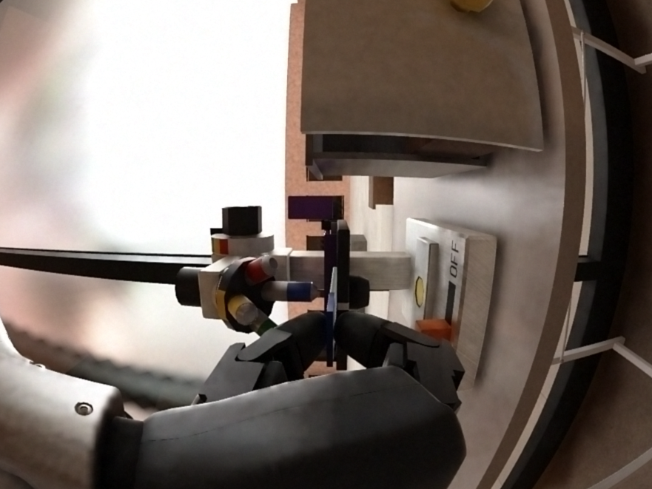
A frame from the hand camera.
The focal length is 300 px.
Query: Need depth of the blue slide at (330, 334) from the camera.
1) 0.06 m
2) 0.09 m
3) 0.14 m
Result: 3
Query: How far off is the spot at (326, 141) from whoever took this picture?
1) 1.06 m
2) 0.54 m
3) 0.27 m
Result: 3
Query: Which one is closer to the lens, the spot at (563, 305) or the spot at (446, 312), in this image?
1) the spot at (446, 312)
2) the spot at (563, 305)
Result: 2
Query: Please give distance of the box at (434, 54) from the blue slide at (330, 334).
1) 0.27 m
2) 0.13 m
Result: 2
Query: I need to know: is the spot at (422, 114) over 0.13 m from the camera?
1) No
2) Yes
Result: 1
